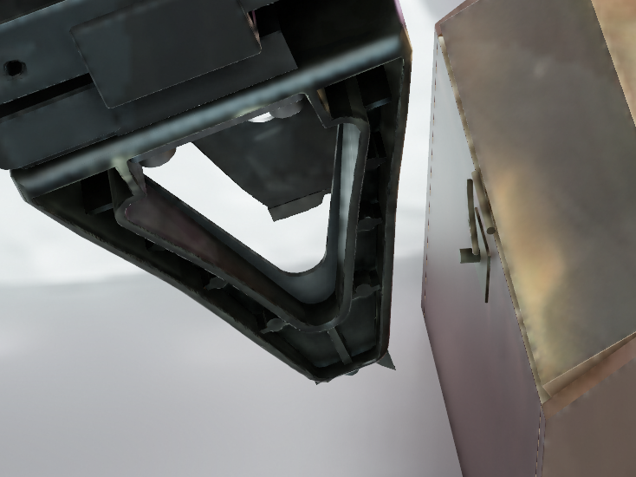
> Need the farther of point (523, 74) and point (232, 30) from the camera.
Comparing point (232, 30) and point (523, 74), the more distant object is point (523, 74).
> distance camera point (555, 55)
The camera's distance to point (555, 55) comes out to 0.590 metres.
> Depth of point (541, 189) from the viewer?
The depth at point (541, 189) is 0.568 metres.
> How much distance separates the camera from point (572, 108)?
In camera coordinates, point (572, 108) has a depth of 0.577 metres.
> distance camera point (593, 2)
The distance from the camera to point (593, 2) is 0.594 metres.
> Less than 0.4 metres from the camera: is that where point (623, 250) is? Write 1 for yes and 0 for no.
0
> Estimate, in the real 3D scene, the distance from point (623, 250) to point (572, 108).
Measured in 3D, the distance from point (623, 250) to point (572, 108) is 0.040 metres.
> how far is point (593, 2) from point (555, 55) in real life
Point (593, 2) lies at a distance from point (555, 55) of about 0.012 metres.
